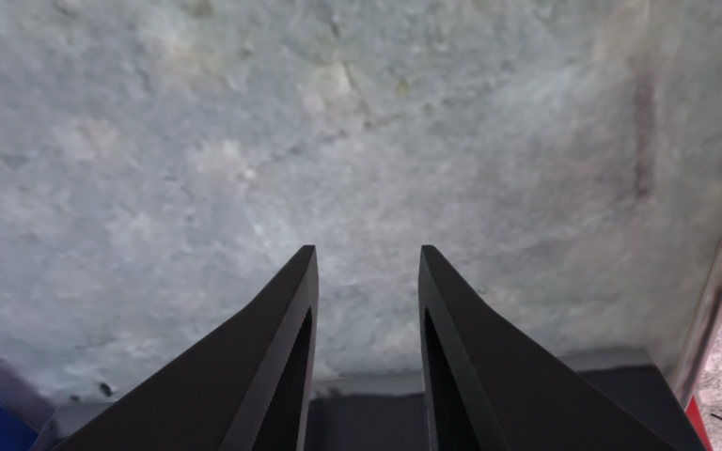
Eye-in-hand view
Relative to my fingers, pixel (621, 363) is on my right.
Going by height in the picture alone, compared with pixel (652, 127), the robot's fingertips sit lower.
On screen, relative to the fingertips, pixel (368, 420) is lower.
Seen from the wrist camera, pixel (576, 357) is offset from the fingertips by 0.122 m right.
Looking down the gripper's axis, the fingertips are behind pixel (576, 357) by 0.084 m.
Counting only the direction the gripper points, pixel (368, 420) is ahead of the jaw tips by 0.058 m.
